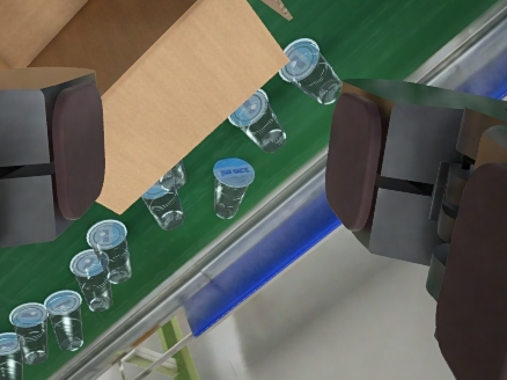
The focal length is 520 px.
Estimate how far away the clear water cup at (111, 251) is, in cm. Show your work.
True size ≈ 4.8 cm
Opposite edges: (96, 253), (128, 249)
Size in pixels = √((128 - 96)² + (253 - 249)²) = 32 px
Distance from the camera = focal length × true size / size in pixels = 520 × 4.8 / 32 = 78.0 cm
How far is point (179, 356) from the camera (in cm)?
117.1
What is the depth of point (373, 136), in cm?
10.9
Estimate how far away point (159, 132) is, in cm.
45.4
